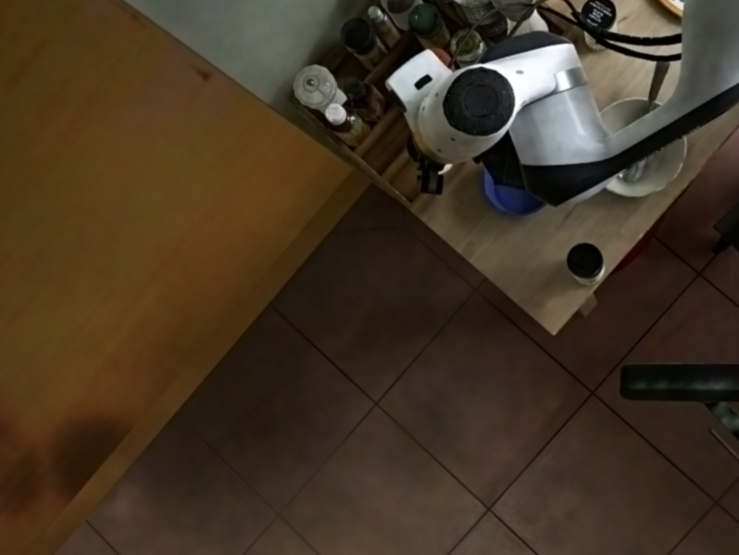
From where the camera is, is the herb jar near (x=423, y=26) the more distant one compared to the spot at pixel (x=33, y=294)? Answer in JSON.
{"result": false}

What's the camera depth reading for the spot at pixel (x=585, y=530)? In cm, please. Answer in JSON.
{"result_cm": 250}

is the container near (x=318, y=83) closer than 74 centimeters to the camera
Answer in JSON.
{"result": false}

